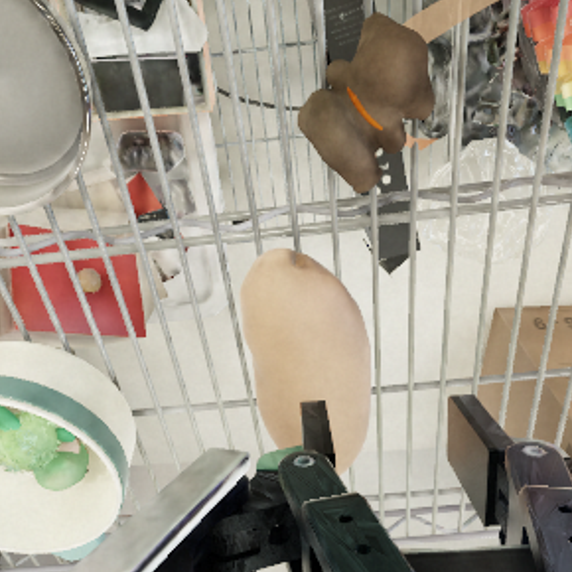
Comparing how far the spot at pixel (517,407) and the spot at pixel (563,91) are from the camera, the farther is the spot at pixel (517,407).
The distance from the spot at pixel (152,87) to the spot at pixel (336,555) is 603 mm.
Between the spot at pixel (48,44) and the spot at pixel (77,498), the one closer to the camera is the spot at pixel (48,44).
The distance between the lens and the spot at pixel (336,555) is 83 mm.
Of the spot at pixel (164,492) and the spot at pixel (152,87), the one with the larger depth is the spot at pixel (152,87).
